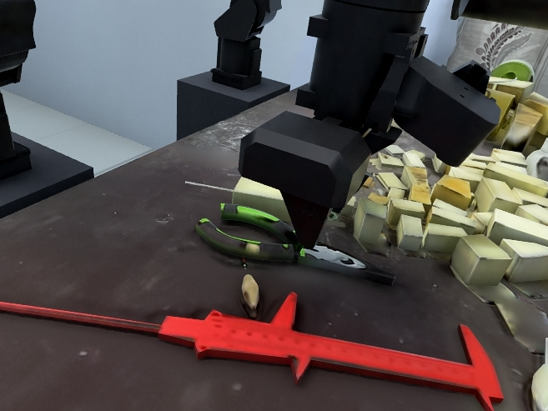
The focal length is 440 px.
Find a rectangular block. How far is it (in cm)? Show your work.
Position in the image: (521, 132)
Opposite edges: (508, 125), (532, 136)
Size in pixels = √((532 − 508)² + (136 − 125)²) = 26 px
Real size ≈ 3.7 cm
Depth = focal length × real size ÷ size in pixels = 440 × 3.7 ÷ 26 = 62.6 cm
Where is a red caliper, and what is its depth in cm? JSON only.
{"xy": [313, 350], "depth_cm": 26.4}
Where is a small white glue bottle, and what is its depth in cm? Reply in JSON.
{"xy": [540, 161], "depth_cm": 50.9}
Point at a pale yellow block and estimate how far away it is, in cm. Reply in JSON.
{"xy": [535, 188], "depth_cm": 43.8}
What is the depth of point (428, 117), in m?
0.24
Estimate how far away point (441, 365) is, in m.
0.27
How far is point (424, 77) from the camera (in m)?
0.23
